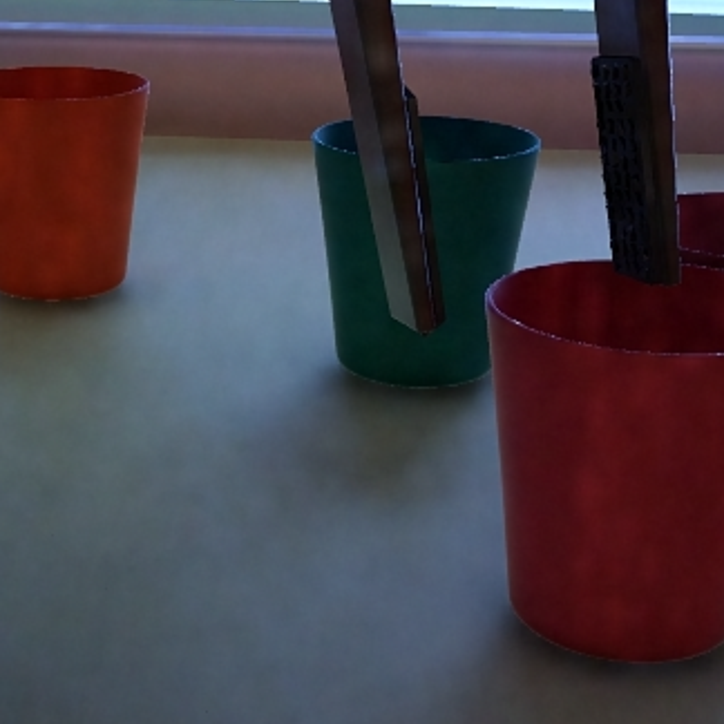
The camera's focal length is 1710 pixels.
Prompt: Next, the distance between the spot at (432, 380) and the pinkish red plastic cup near (651, 454).
Response: 20.3 cm

Prompt: How much farther off is the orange red plastic cup near (61, 128) than the spot at (325, 448)?
Response: 10.1 cm

Prompt: Can you tell how far the pinkish red plastic cup near (651, 454) is from the camera?
Response: 37.5 cm

Prompt: Depth ordering question: the spot at (90, 166) in front of the spot at (544, 548) relative to the camera? (yes/no)
Response: no

Prompt: Does the spot at (307, 282) appear closer to the camera than the spot at (275, 716) in this picture? (yes/no)
Response: no

